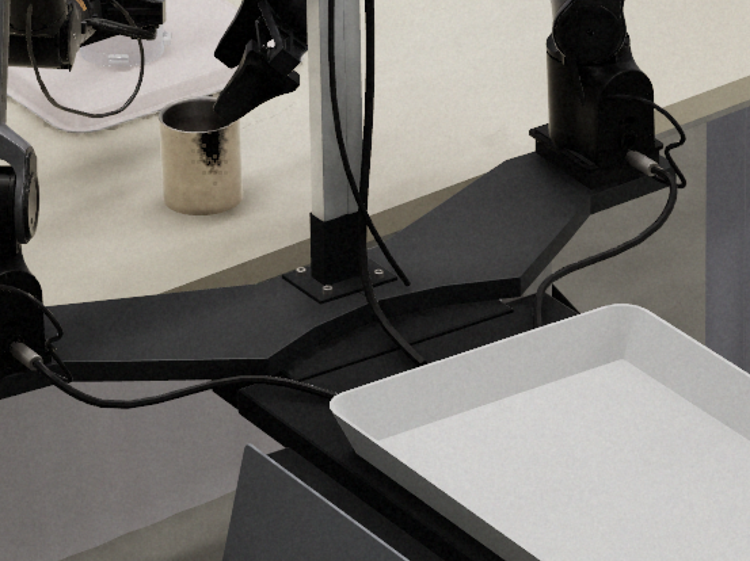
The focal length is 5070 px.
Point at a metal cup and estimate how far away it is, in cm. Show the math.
Location: (193, 149)
Edges: (197, 96), (204, 215)
Size in the image = sqrt((204 - 197)**2 + (215 - 96)**2) = 119 px
True size ~ 10.5 cm
Depth = focal length * true size / size in the image = 5070 * 10.5 / 119 = 447.4 cm
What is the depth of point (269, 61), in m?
4.225
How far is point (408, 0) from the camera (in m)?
4.714
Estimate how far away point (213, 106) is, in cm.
427.3
